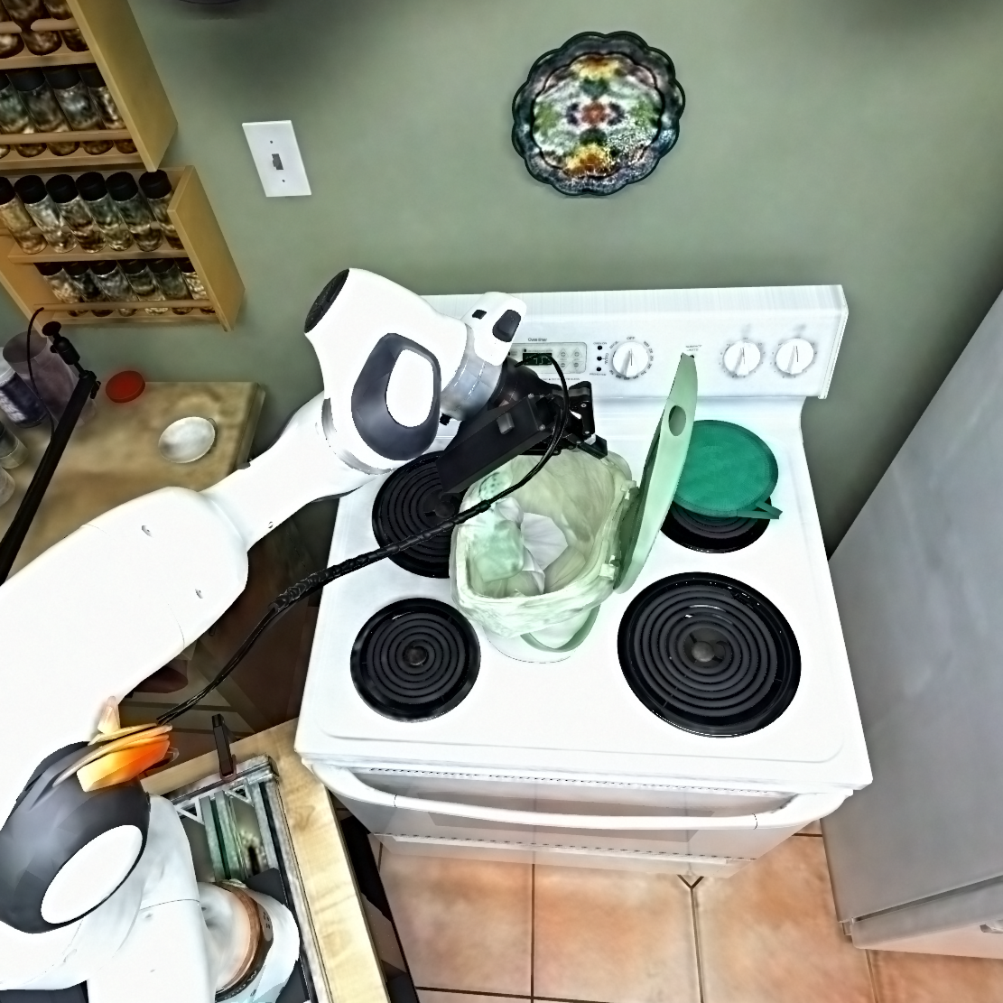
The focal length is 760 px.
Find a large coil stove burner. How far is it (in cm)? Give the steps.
Pixel: (704, 650)
Endpoints: (637, 662), (771, 638)
Span in the image = √((771 − 637)² + (662 − 638)²) = 136 px
True span ≈ 18.9 cm
Distance from the camera = focal length × true span / span in the image = 760 × 18.9 / 136 = 105.6 cm
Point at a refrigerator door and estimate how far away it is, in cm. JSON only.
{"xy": [989, 926], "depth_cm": 109.9}
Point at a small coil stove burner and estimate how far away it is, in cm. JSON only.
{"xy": [748, 524], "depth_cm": 116.2}
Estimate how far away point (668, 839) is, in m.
1.355
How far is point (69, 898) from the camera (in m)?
0.457
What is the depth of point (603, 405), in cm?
129.0
